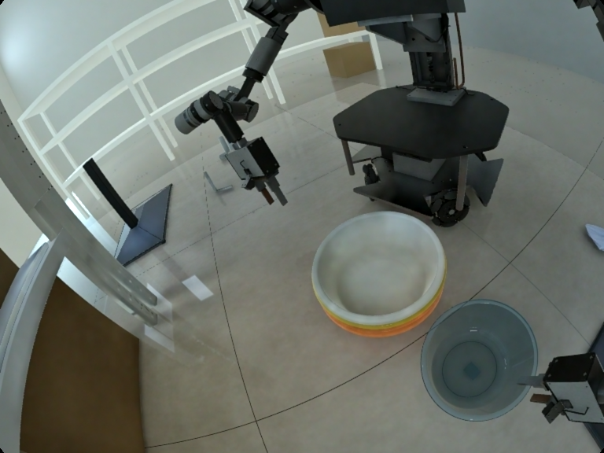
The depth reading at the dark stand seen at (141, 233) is 1.244 m.
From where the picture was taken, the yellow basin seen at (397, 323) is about 0.432 m away.
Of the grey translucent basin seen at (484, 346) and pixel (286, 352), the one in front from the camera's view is the grey translucent basin seen at (484, 346).
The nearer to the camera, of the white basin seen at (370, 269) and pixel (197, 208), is the white basin seen at (370, 269).
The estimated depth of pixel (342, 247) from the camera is 0.649 m.
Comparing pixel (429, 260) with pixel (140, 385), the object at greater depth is pixel (140, 385).
